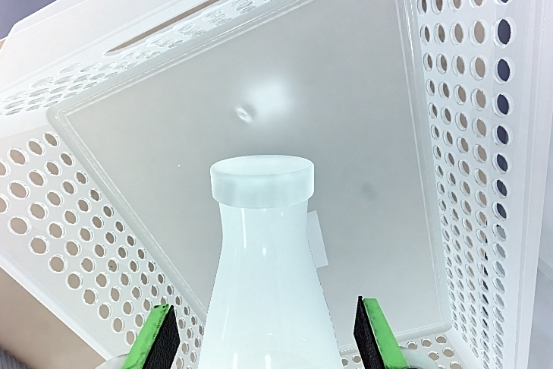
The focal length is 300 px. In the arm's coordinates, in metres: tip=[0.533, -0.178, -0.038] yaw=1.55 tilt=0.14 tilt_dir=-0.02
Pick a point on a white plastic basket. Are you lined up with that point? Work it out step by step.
White plastic basket: at (381, 119)
Where the gripper would land: (266, 237)
Gap right in the image ≈ 0.068 m
Gap up in the image ≈ 0.070 m
Image right, in the arm's axes = (cos(yaw), sin(yaw)) = (cos(1.55), sin(1.55)) = (0.021, 1.000)
Image up, in the arm's axes = (-sin(yaw), cos(yaw)) = (-1.000, 0.021)
Move = gap right × image right + gap up × image up = 0.068 × (0.021, 1.000) + 0.070 × (-1.000, 0.021) = (-0.069, 0.069) m
Target = tip + move = (0.533, -0.178) + (-0.069, 0.069) = (0.464, -0.109) m
Length of the move = √((-0.069)² + 0.069²) = 0.098 m
Lined up (within 0.02 m)? 0.098 ≥ 0.02, so no
